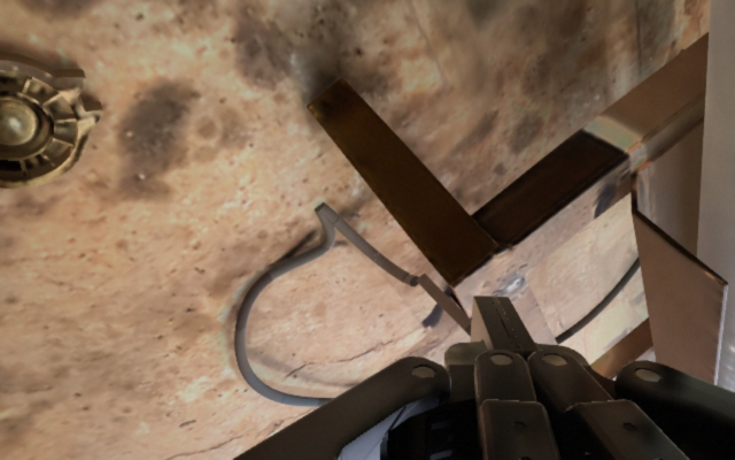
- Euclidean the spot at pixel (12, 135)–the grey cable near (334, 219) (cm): 20.4
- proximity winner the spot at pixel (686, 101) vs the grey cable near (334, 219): spot at pixel (686, 101)
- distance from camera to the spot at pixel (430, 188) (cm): 27.3
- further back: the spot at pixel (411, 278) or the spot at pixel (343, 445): spot at pixel (411, 278)
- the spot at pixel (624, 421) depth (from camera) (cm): 9.3
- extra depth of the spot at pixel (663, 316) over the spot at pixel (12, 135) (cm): 5.6
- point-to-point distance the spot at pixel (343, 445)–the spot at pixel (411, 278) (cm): 30.2
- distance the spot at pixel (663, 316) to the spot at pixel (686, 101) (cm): 12.8
